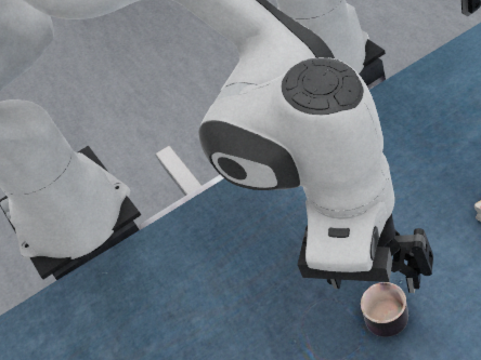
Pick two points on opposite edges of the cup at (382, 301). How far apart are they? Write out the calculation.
True size: about 6.7 cm
Endpoints: (376, 283), (393, 334)
Size in the image = sqrt((393 - 376)^2 + (334 - 283)^2) = 54 px
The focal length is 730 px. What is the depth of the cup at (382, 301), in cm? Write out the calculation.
Distance from the camera = focal length * true size / size in the image = 730 * 6.7 / 54 = 90.6 cm
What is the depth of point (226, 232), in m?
1.08
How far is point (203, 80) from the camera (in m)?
2.50
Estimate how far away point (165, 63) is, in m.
2.60
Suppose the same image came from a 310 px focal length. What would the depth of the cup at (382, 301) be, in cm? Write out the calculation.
Distance from the camera = focal length * true size / size in the image = 310 * 6.7 / 54 = 38.5 cm
